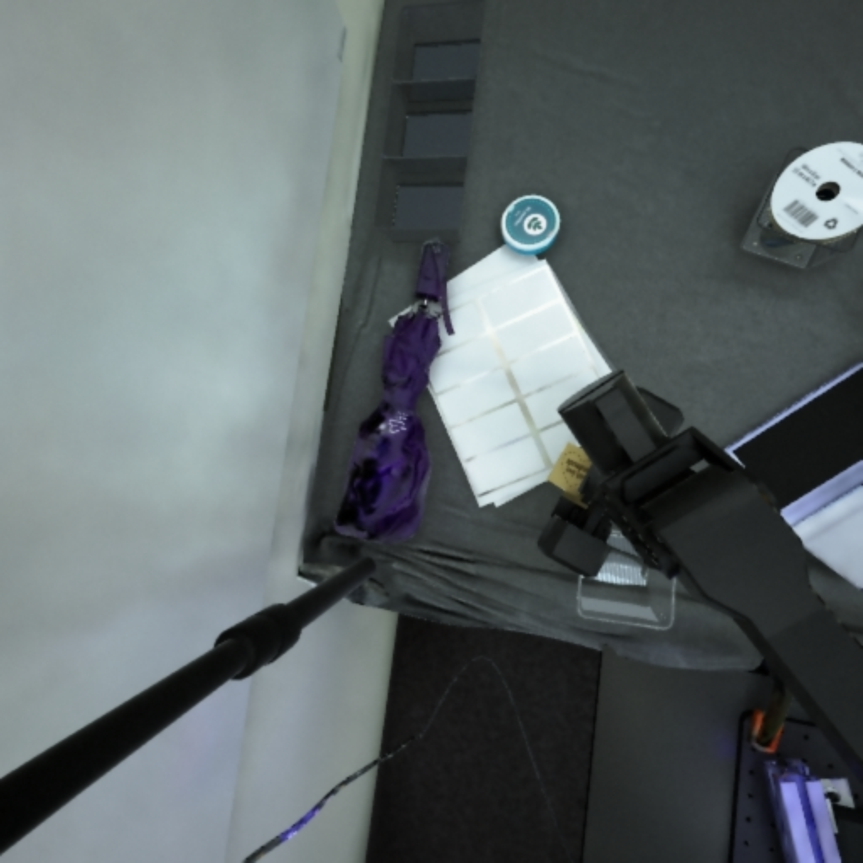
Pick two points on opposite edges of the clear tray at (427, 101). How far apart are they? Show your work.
Physical size ≈ 12.7 cm
Opposite edges: (386, 115), (473, 125)
Apparent size = sqrt((473 - 386)^2 + (125 - 115)^2) = 88 px
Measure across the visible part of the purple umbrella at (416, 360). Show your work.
Physical size ≈ 40.6 cm
Opposite edges: (373, 541), (445, 244)
Apparent size = sqrt((445 - 373)^2 + (541 - 244)^2) = 306 px
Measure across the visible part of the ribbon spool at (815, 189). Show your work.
Physical size ≈ 9.8 cm
Opposite edges: (815, 148), (815, 241)
Apparent size = 241 - 148 = 93 px
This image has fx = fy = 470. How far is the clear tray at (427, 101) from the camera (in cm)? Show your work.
Depth = focal length * physical size / apparent size = 470 * 12.7 / 88 = 67.8 cm
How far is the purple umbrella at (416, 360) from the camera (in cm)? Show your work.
Depth = focal length * physical size / apparent size = 470 * 40.6 / 306 = 62.4 cm
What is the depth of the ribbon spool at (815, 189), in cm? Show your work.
Depth = focal length * physical size / apparent size = 470 * 9.8 / 93 = 49.5 cm
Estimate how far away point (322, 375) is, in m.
0.68
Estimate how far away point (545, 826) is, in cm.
124.2
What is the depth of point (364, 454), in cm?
60.5
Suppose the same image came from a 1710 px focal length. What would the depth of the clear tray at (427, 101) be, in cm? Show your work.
Depth = focal length * physical size / apparent size = 1710 * 12.7 / 88 = 246.8 cm
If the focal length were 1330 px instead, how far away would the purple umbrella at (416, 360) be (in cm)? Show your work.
Depth = focal length * physical size / apparent size = 1330 * 40.6 / 306 = 176.5 cm
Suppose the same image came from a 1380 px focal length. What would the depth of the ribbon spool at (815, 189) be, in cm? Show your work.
Depth = focal length * physical size / apparent size = 1380 * 9.8 / 93 = 145.4 cm
